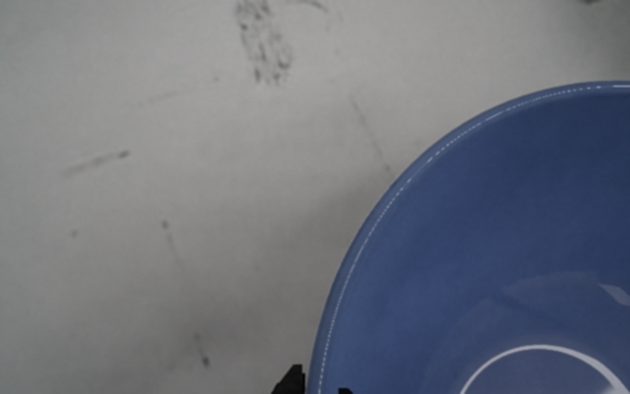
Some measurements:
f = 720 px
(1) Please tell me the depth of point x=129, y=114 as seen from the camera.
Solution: Roughly 0.284 metres.
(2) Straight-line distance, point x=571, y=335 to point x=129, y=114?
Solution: Roughly 0.187 metres.
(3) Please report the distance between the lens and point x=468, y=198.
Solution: Roughly 0.148 metres.
